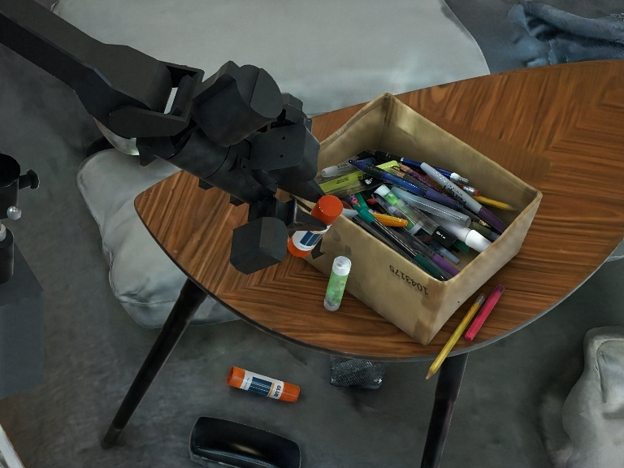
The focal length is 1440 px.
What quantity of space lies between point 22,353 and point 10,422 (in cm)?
58.2

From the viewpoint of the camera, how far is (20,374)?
1.667 meters

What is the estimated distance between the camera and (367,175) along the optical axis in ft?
5.590

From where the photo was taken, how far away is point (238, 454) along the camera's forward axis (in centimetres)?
198.1

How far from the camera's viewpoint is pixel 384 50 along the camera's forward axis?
2311 millimetres

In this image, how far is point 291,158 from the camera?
1.375 metres

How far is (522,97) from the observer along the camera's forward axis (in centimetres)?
191.3

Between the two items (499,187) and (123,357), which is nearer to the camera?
(499,187)

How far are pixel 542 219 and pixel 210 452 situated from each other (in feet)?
1.862

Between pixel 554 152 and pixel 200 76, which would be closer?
pixel 200 76

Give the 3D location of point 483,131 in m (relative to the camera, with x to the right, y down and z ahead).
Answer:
(0.221, -0.132, 1.858)

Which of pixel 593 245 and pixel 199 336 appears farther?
pixel 199 336

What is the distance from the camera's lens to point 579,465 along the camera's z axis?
2071 mm

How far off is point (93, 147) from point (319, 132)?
0.667 m

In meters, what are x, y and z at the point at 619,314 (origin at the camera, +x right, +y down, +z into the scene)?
(0.490, 0.129, 2.295)

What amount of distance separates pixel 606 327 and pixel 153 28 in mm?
849

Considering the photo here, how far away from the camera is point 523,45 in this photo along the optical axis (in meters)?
2.730
